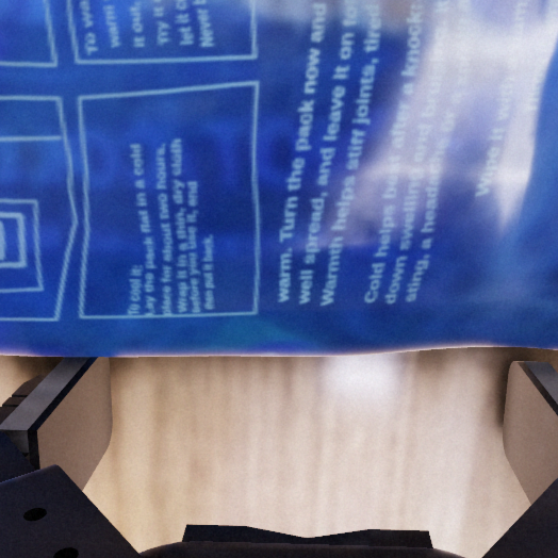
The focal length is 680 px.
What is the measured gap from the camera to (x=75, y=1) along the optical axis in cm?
11.4

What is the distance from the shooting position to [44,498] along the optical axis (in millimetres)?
81

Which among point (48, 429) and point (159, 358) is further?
point (159, 358)

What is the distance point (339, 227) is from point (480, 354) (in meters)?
0.047

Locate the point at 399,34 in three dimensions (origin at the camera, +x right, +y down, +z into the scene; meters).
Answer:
(0.020, -0.040, 0.111)

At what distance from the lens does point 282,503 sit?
0.155 meters

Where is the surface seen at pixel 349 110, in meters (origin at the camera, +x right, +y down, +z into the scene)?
(0.012, -0.029, 0.115)

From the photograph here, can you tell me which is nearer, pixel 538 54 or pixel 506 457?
pixel 538 54

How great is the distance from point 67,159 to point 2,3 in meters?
0.027

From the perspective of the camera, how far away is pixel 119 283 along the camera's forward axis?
4.92 inches

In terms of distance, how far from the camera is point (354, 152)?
117 millimetres

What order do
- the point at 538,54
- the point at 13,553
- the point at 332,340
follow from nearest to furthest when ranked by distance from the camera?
the point at 13,553
the point at 538,54
the point at 332,340

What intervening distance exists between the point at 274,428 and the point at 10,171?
0.248 feet

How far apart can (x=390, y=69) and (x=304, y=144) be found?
0.019 meters

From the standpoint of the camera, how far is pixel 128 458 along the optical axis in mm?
154

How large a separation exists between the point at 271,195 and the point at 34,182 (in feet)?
0.134

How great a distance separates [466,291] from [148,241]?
0.059m

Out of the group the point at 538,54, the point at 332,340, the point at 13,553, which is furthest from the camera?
the point at 332,340

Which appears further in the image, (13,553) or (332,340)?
(332,340)

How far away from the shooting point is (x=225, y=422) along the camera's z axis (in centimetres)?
15.0

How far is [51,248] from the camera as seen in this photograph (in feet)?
0.400

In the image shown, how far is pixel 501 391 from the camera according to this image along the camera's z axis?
146mm

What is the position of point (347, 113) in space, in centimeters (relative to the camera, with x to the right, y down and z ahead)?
(1.2, -2.8, 11.5)
